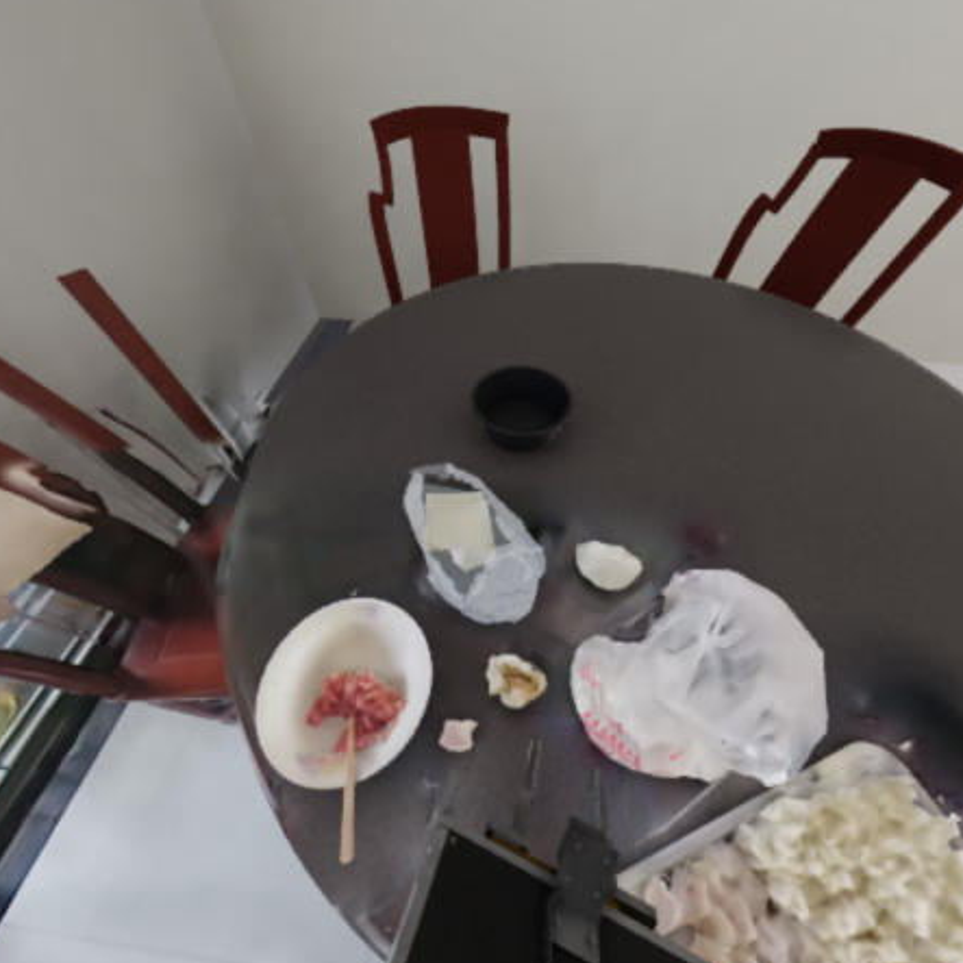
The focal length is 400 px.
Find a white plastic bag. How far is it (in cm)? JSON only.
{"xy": [707, 674], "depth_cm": 40.7}
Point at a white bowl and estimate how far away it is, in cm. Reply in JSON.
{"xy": [390, 633], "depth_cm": 47.3}
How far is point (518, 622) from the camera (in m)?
0.511
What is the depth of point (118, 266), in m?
1.151
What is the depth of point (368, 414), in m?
0.737
